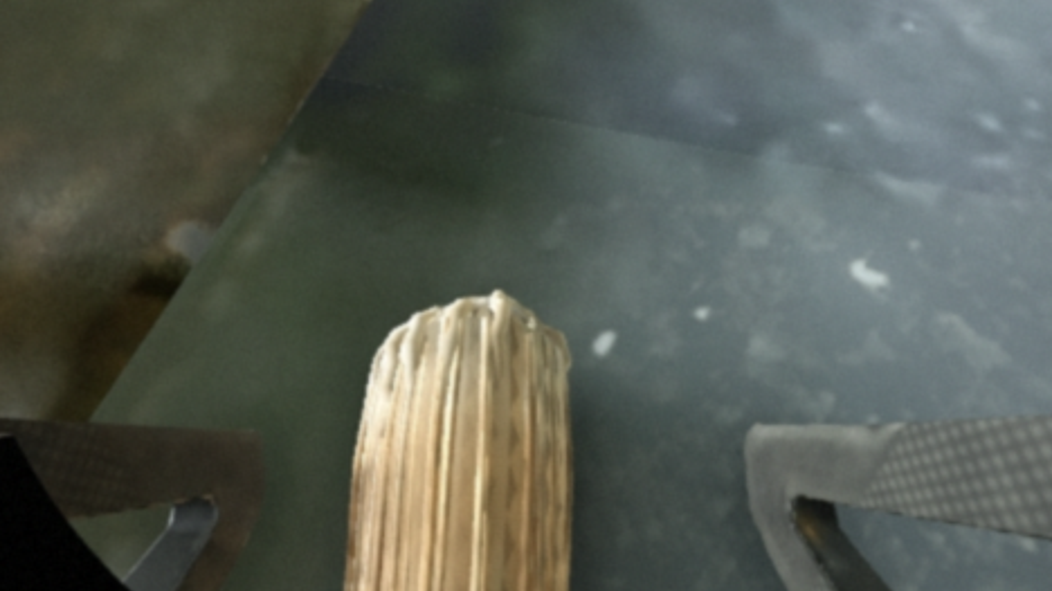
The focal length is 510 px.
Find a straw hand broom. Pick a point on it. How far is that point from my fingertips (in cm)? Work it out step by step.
Where the fingertips would meet: pixel (504, 464), depth ≈ 9.0 cm
Straw hand broom: pixel (475, 392), depth ≈ 8.2 cm
Ahead = object depth - fingertip depth = 8.2 - 9.0 = -0.8 cm
Right of the fingertips ≈ -0.5 cm
Down from the fingertips ≈ -1.4 cm
Total distance = √(ahead² + right² + down²) = √((-0.8)² + (-0.5)² + (-1.4)²) = 1.7 cm
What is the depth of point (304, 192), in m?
0.15
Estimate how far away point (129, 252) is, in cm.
29.2
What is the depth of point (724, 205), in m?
0.15
